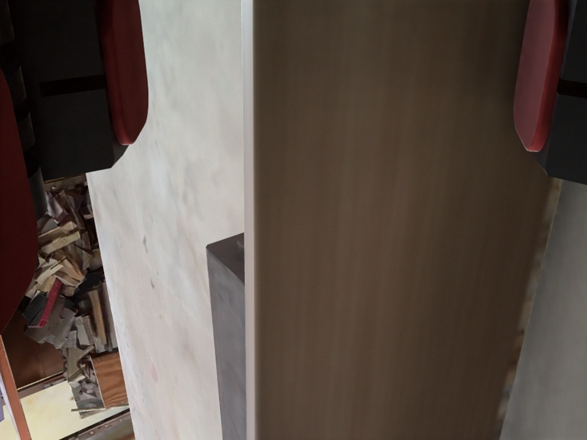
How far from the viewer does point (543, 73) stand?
130mm

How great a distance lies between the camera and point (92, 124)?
0.434ft

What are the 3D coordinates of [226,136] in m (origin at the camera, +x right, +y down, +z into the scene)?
(-0.044, -0.054, 0.413)

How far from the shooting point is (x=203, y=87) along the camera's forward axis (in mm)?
421

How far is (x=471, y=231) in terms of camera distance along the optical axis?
0.635ft

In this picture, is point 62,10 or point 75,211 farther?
point 75,211

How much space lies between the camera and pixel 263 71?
0.519 ft

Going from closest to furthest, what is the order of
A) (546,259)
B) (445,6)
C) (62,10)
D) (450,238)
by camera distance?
1. (62,10)
2. (445,6)
3. (450,238)
4. (546,259)

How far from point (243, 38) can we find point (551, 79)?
83 mm

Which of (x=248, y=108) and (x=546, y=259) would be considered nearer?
(x=248, y=108)

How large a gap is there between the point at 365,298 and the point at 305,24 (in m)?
0.086

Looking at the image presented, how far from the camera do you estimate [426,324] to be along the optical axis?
0.207 meters

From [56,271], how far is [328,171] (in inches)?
69.62

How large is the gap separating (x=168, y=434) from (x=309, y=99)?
0.710 meters

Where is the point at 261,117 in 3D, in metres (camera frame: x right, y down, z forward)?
(-0.008, -0.026, 0.164)

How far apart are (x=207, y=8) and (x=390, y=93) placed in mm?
250

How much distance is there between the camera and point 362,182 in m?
0.178

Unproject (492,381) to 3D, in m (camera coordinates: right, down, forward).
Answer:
(0.071, 0.057, 0.226)

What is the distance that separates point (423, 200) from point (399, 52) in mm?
44

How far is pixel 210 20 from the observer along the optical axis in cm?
38.6

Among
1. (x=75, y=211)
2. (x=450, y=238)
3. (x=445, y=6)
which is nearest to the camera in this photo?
(x=445, y=6)

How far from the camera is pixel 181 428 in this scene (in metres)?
0.725

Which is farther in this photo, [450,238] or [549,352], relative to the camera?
[549,352]
